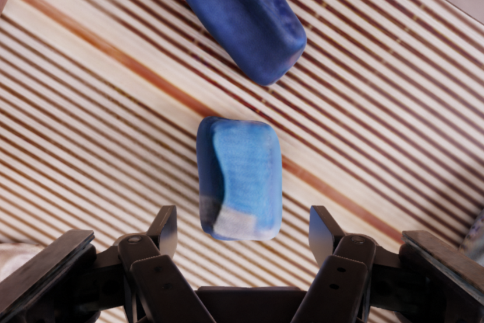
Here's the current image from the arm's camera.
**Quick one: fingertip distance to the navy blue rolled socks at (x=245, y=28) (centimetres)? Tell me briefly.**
It's 10.4 cm.

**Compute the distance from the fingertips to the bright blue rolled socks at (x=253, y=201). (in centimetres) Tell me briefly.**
2.5 cm from the fingertips.

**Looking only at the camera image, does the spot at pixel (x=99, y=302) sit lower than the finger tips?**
Yes.

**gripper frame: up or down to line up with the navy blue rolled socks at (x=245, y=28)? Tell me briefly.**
Go up.

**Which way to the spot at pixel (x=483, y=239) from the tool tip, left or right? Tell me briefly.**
Right!

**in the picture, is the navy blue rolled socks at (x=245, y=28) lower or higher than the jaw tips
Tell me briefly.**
The navy blue rolled socks at (x=245, y=28) is higher in the picture.

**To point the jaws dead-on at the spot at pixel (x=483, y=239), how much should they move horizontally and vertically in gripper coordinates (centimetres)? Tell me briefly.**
It's 16.4 cm to the right and 3.3 cm down.

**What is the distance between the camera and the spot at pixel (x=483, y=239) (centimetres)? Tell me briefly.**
21.9 cm from the camera.

